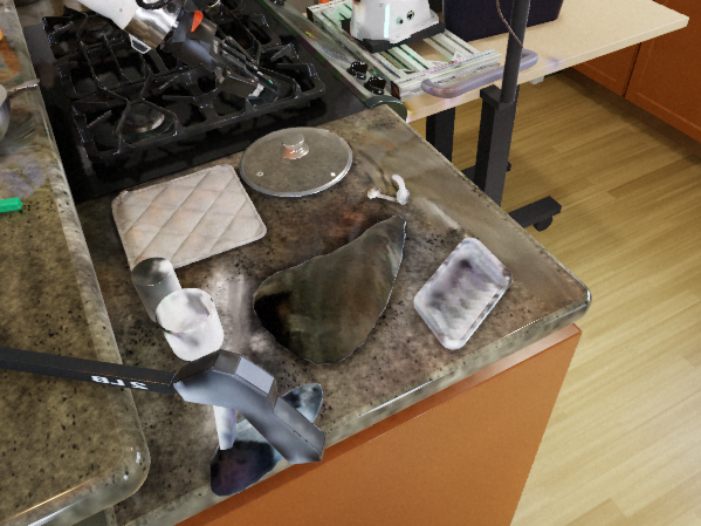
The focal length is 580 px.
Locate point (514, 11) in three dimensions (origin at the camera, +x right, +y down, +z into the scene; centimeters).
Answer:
(32.1, -49.2, 114.5)

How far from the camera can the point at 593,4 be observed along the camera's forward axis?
1594 mm

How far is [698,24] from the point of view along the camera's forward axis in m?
2.118

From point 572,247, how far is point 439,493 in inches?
55.65

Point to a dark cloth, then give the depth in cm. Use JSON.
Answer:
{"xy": [349, 289], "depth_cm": 76.4}

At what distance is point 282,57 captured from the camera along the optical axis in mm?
1277

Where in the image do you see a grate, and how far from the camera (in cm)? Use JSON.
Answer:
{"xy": [186, 75], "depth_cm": 114.1}

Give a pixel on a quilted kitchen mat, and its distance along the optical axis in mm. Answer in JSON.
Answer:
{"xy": [213, 227], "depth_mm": 891}

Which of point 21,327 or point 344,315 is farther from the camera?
point 344,315

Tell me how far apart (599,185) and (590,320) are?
2.323ft

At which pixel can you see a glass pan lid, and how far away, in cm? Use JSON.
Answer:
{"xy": [286, 152], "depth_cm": 97.1}

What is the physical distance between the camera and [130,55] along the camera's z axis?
1322mm

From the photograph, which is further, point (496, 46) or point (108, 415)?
point (496, 46)

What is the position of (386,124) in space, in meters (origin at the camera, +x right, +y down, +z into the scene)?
(0.067, -0.254, 1.074)

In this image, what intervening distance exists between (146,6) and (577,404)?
1492 millimetres

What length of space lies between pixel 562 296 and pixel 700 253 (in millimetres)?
1586

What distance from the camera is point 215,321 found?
0.717 metres

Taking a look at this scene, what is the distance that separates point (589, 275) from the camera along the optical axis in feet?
6.551

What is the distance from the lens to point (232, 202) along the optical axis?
3.054 ft

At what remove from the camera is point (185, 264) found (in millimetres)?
845

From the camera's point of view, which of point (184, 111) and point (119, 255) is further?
point (184, 111)
